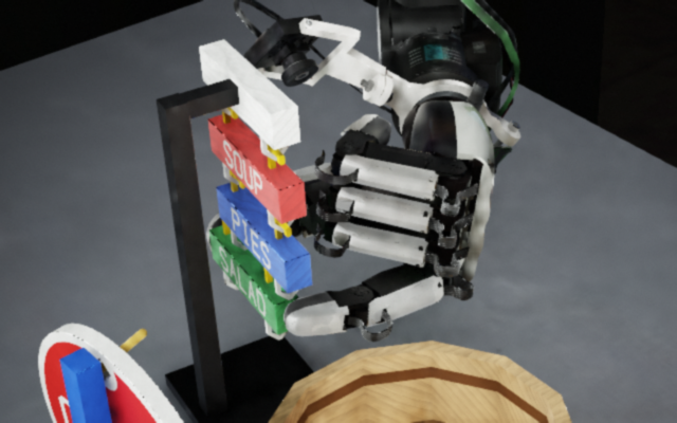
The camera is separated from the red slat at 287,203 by 725 mm.
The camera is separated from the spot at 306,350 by 875 mm.
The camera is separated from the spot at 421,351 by 750 mm.
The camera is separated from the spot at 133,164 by 1064 mm.
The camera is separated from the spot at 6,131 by 1114 mm.
